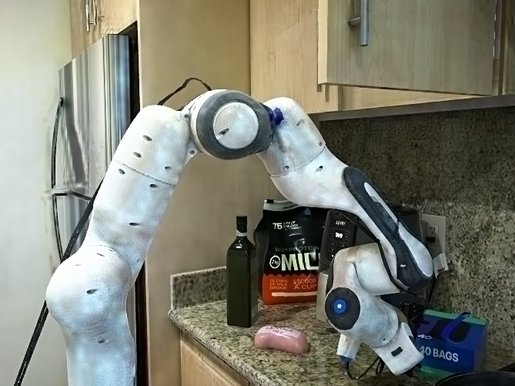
Planning a pinch grasp on the dark green bottle at (237, 312): how wide is it (m)?

Probably around 0.09 m.

What size is the pink packet along its longest edge (m)?

I make the pink packet about 0.13 m.

With the gripper opened to 0.02 m, will the pink packet fit between the fingers? Yes or no?

no

Estimate the physical length of the dark green bottle at (237, 312) from the picture. Use m.

around 0.29 m

Measure how far the pink packet at (295, 344) and the fridge door at (86, 160) are from each other. Use m.

About 0.93 m.

